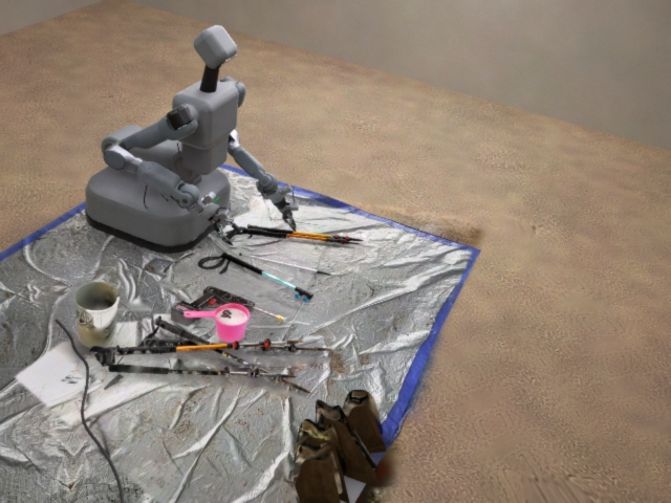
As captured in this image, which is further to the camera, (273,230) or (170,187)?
(273,230)

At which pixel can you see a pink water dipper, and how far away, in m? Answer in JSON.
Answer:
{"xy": [228, 334], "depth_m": 3.108}

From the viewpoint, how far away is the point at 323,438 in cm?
263.5

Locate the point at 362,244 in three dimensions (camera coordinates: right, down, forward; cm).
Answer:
(13.9, -3.6, 389.2)

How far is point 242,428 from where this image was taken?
9.097 feet

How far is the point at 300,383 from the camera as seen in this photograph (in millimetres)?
3004

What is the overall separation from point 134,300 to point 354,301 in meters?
0.996

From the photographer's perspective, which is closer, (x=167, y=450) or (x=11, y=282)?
(x=167, y=450)

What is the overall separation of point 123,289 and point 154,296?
14.6cm

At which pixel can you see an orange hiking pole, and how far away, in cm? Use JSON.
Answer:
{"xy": [146, 351], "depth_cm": 298.3}

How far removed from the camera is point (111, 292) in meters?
3.016

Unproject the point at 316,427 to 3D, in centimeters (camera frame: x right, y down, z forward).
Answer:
(-6.8, 61.6, 262.0)

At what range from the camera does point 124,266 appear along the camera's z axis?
348.0cm

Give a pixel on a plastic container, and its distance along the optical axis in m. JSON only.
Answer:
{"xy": [99, 331], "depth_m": 2.957}

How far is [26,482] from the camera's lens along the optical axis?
2.463 meters

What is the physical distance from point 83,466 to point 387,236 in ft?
6.603

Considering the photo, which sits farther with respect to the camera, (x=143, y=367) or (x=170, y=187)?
(x=170, y=187)

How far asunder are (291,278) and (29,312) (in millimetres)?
1168

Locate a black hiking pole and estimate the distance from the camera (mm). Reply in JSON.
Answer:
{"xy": [109, 357], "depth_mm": 2935}

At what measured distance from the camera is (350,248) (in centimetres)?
384.6

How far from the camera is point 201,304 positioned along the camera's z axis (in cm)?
325.9
